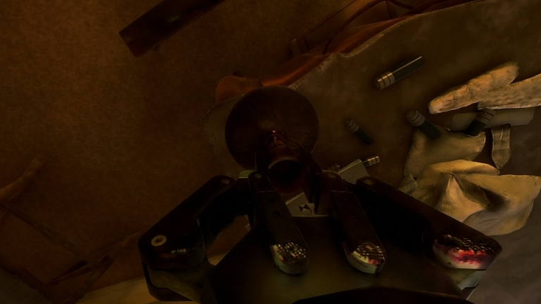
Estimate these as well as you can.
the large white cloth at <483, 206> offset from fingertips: 9.1 inches right, then 3.0 inches down, then 1.8 inches forward
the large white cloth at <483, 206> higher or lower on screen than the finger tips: lower
